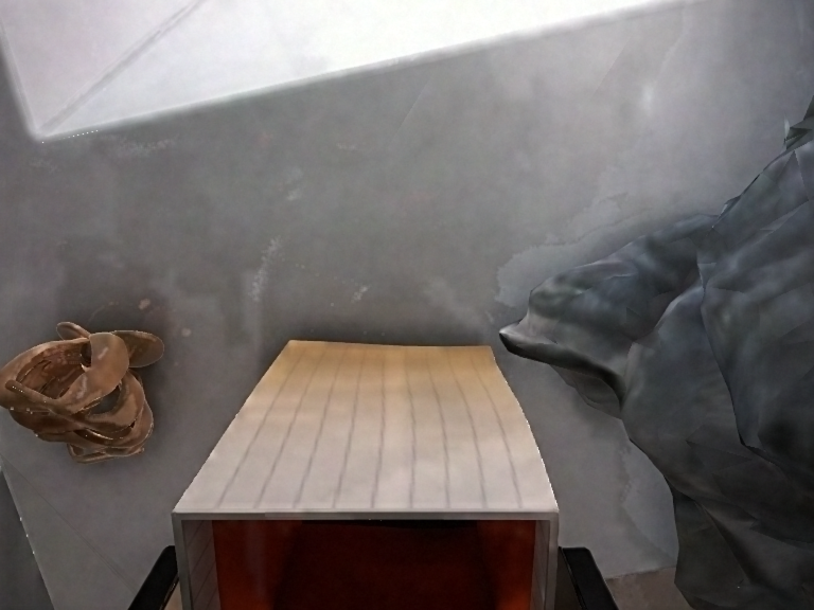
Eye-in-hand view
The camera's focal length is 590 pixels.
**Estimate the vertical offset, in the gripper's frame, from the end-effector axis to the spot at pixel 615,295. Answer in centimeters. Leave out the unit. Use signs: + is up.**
5.8

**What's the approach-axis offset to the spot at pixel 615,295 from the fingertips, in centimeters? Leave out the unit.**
2.9

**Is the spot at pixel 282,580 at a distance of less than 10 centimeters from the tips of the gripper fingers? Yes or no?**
yes

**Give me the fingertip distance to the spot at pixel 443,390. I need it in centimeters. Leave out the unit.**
4.2

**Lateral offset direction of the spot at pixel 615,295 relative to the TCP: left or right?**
right

